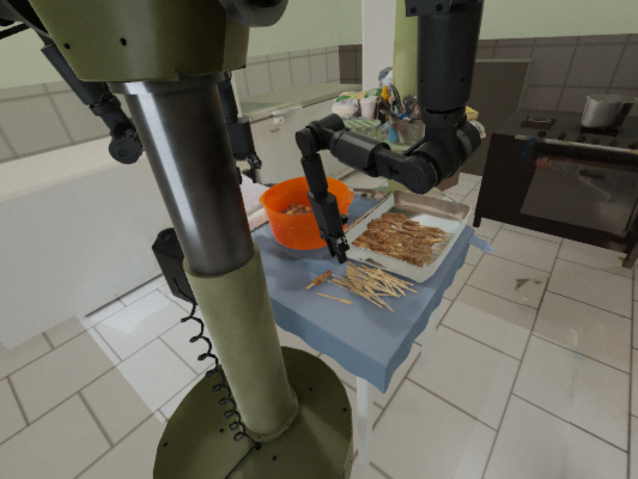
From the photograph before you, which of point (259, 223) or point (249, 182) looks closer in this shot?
point (259, 223)

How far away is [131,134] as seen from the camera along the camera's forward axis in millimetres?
788

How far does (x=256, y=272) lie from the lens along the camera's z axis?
671 mm

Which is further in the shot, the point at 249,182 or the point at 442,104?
the point at 249,182

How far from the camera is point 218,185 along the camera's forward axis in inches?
21.36

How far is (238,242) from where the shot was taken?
2.021 ft

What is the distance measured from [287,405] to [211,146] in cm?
77.7

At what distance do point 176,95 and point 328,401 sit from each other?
93.9cm

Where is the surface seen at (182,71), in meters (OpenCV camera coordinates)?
(-0.169, -0.209, 0.400)

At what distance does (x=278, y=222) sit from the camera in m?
1.020

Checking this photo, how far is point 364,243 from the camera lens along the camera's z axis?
3.349 ft

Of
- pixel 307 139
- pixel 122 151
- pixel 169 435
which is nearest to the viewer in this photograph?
pixel 307 139

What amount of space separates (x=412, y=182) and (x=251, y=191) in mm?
910

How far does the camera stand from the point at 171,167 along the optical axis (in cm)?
50.4

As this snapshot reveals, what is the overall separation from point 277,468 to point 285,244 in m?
0.639

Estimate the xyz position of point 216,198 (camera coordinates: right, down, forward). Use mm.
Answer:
(-175, -71, 548)

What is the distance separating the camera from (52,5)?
1.291ft
